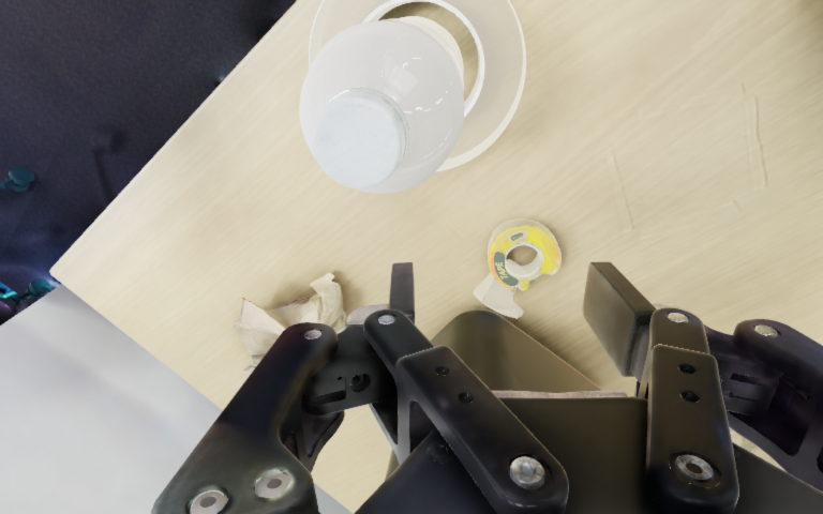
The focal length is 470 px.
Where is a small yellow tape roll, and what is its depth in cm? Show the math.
Position in the image: (552, 259)
Opposite edges: (483, 302), (545, 227)
Size in the image = √((545 − 483)² + (302 − 227)²) = 97 px
Actual size ≈ 7.6 cm
Distance from the camera = focal length × actual size / size in the image = 470 × 7.6 / 97 = 36.8 cm
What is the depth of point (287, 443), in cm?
9.8
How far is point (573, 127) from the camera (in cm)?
31.4
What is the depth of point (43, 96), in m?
1.196
